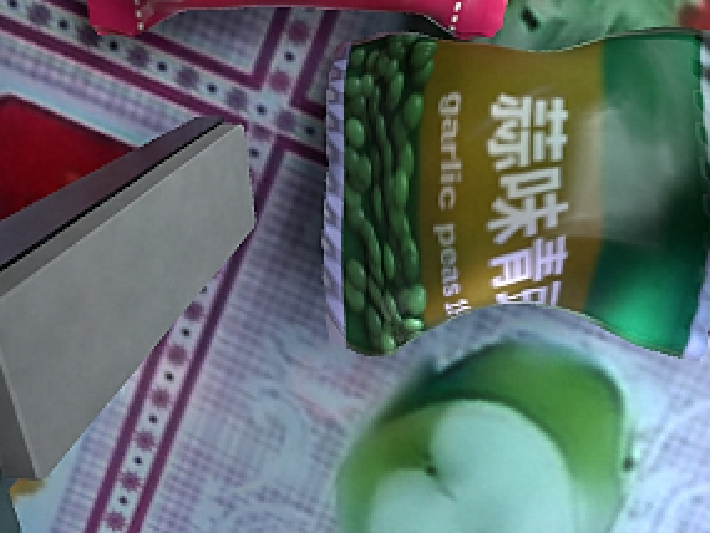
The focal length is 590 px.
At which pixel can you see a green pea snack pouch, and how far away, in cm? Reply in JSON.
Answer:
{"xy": [604, 143], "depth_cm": 7.7}

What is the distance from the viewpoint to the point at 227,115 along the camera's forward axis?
109 millimetres

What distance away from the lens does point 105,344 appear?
0.217 feet

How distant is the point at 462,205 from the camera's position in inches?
3.18

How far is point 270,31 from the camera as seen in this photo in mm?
102

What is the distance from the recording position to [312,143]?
10.6 centimetres

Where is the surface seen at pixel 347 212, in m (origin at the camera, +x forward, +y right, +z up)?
(0.095, 0.000, 0.010)

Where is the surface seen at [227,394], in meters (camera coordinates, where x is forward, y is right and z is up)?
(0.125, -0.022, -0.022)

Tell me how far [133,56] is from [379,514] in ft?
0.318

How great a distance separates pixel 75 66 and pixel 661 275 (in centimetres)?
10.7

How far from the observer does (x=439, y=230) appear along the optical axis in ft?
0.272

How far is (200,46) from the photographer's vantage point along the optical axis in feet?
0.347

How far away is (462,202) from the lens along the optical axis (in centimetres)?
8.1

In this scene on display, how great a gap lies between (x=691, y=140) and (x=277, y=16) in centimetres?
7.2
